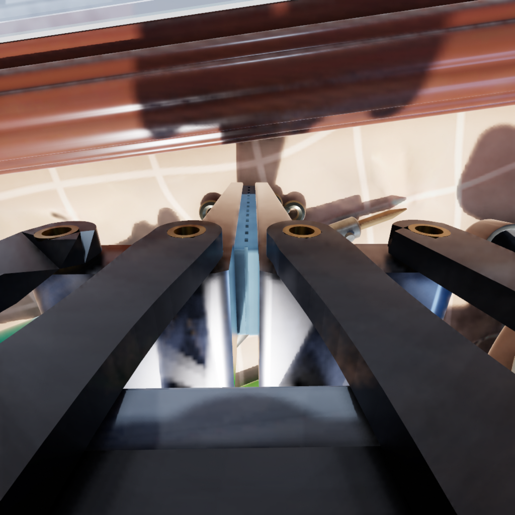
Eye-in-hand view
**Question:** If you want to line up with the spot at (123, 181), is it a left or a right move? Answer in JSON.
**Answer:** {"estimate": "left"}

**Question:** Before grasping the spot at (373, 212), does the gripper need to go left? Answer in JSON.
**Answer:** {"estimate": false}

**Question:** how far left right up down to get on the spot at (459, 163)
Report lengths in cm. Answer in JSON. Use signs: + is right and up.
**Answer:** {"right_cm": 8.7, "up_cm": 1.7}

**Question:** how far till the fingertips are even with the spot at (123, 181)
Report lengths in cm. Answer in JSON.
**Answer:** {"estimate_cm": 1.3}

